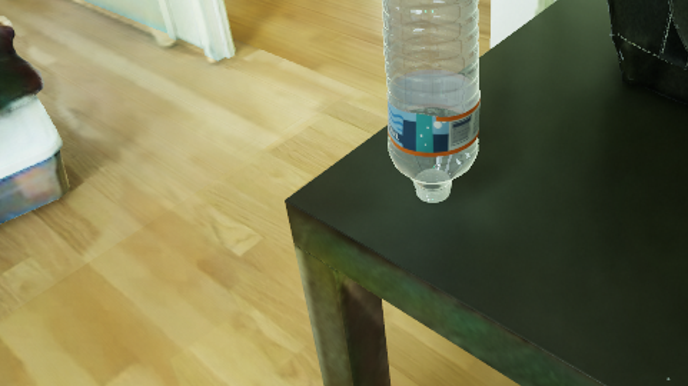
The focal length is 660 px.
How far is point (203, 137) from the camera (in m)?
1.414
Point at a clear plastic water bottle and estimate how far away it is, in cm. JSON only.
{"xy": [441, 102], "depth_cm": 43.4}
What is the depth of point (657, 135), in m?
0.551
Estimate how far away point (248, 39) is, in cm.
176.9
